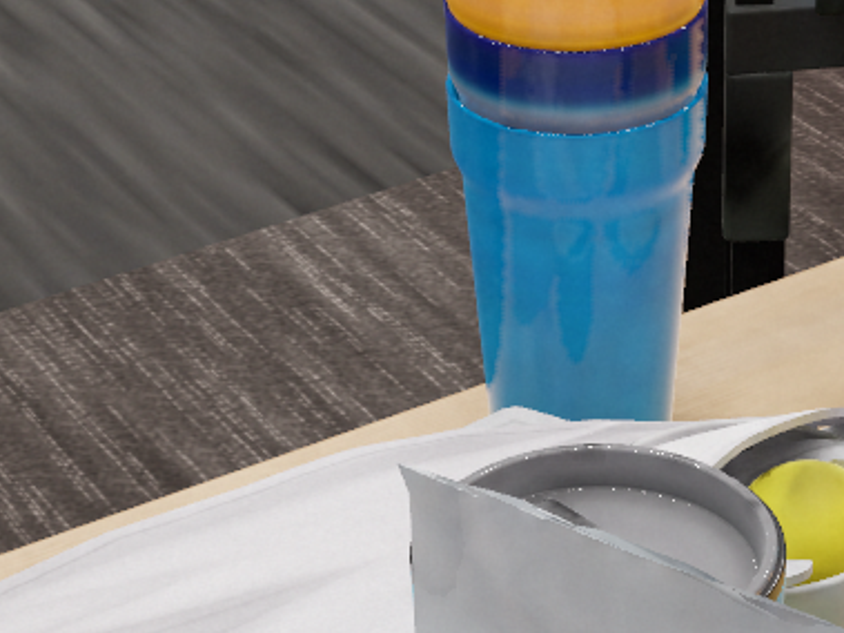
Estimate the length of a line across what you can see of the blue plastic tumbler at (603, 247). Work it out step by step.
Actual size ~ 7.4 cm
Edge pixels: (469, 247), (687, 247)
Apparent size = 687 - 469 = 218 px
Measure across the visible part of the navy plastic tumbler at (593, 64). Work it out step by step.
Actual size ~ 8.5 cm
Edge pixels: (447, 67), (705, 62)
Apparent size = sqrt((705 - 447)**2 + (67 - 62)**2) = 258 px
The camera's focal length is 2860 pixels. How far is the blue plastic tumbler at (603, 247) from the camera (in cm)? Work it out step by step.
Distance from the camera = focal length * actual size / apparent size = 2860 * 7.4 / 218 = 97.1 cm
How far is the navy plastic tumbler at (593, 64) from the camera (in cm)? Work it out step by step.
Distance from the camera = focal length * actual size / apparent size = 2860 * 8.5 / 258 = 94.2 cm
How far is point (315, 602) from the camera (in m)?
0.764
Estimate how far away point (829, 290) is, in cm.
113.5
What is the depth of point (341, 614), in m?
0.754
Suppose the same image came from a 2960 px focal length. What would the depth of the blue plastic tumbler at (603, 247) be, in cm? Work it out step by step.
Distance from the camera = focal length * actual size / apparent size = 2960 * 7.4 / 218 = 100.5 cm
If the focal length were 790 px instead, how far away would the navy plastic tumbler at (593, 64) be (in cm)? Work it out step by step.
Distance from the camera = focal length * actual size / apparent size = 790 * 8.5 / 258 = 26.0 cm
